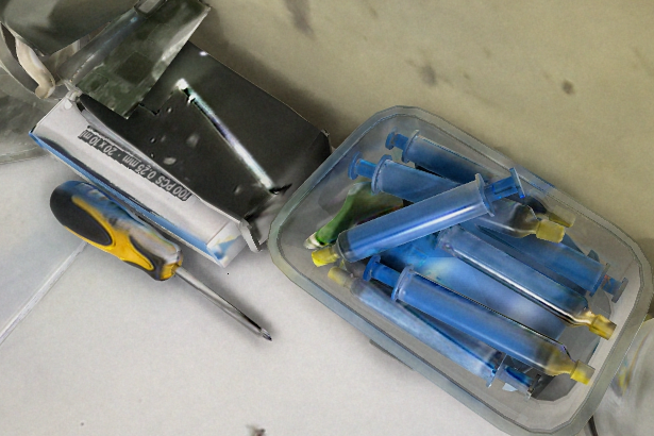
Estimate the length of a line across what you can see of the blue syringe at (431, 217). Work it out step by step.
True span ≈ 10.7 cm
Edges: (318, 266), (519, 180)
Apparent span = √((519 - 318)² + (266 - 180)²) = 219 px
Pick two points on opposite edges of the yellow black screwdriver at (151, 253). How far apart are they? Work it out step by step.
True span ≈ 15.5 cm
Edges: (54, 189), (266, 330)
Apparent span = √((266 - 54)² + (330 - 189)²) = 255 px
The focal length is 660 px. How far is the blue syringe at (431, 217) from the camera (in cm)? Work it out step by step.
Distance = focal length × true span / apparent span = 660 × 10.7 / 219 = 32.2 cm
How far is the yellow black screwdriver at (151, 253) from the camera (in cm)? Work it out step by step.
Distance = focal length × true span / apparent span = 660 × 15.5 / 255 = 40.1 cm
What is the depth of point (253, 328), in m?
0.373
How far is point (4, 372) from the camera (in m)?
0.387
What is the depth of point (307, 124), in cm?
38.1
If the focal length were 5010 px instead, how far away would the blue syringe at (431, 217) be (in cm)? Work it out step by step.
Distance = focal length × true span / apparent span = 5010 × 10.7 / 219 = 244.8 cm
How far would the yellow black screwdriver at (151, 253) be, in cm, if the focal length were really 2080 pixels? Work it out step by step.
Distance = focal length × true span / apparent span = 2080 × 15.5 / 255 = 126.4 cm
